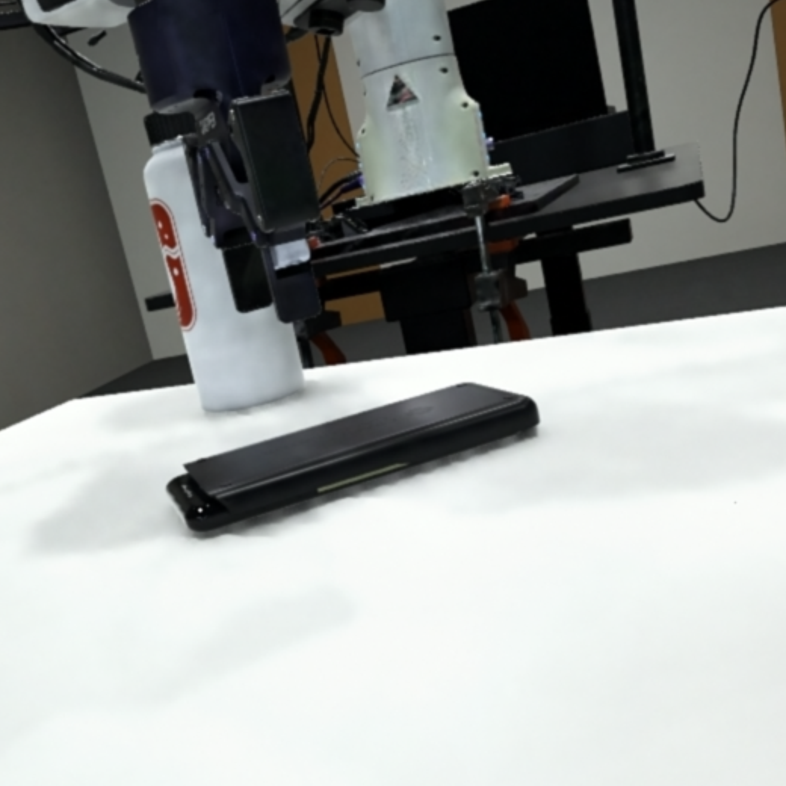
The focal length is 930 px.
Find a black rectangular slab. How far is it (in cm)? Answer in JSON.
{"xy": [419, 433], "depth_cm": 48.8}
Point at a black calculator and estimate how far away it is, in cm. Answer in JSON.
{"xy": [206, 514], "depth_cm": 45.8}
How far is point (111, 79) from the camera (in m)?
0.610
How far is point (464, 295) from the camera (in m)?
1.001
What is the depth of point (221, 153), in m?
0.456
